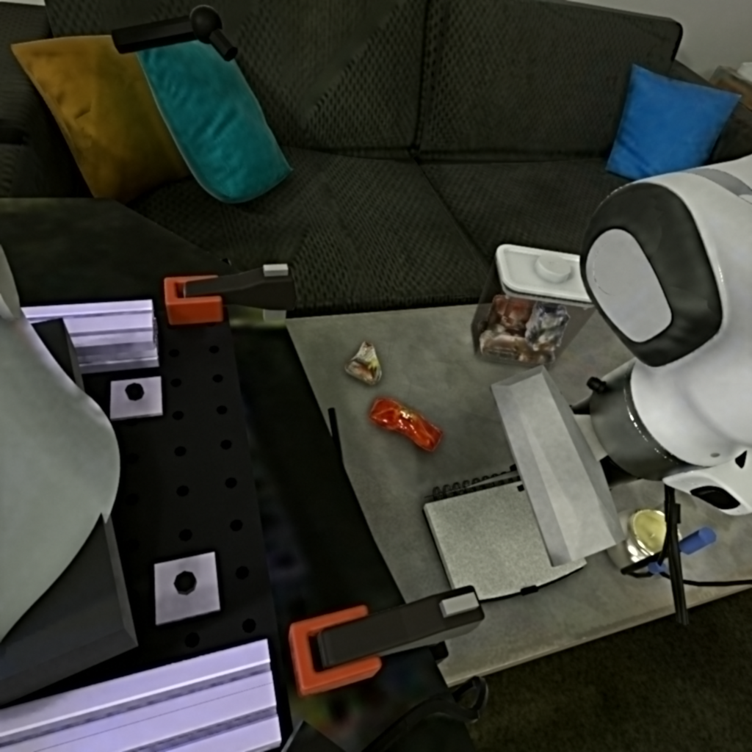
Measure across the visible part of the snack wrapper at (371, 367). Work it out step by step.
True size ≈ 4.8 cm
Opposite edges: (355, 355), (380, 375)
Size in pixels = √((380 - 355)² + (375 - 355)²) = 32 px
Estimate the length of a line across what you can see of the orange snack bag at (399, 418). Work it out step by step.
True size ≈ 10.4 cm
Opposite edges: (373, 405), (439, 439)
Size in pixels = √((439 - 373)² + (439 - 405)²) = 74 px
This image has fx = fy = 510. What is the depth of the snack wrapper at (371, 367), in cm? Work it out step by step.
Depth = focal length × true size / size in pixels = 510 × 4.8 / 32 = 76.5 cm
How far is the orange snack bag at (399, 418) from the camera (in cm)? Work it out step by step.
Depth = focal length × true size / size in pixels = 510 × 10.4 / 74 = 71.7 cm
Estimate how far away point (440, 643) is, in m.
0.29
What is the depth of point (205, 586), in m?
0.25
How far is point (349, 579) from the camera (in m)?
0.28
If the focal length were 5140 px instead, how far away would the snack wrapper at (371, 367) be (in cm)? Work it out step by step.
Depth = focal length × true size / size in pixels = 5140 × 4.8 / 32 = 771.0 cm
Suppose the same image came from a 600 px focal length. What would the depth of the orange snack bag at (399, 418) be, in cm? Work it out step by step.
Depth = focal length × true size / size in pixels = 600 × 10.4 / 74 = 84.3 cm
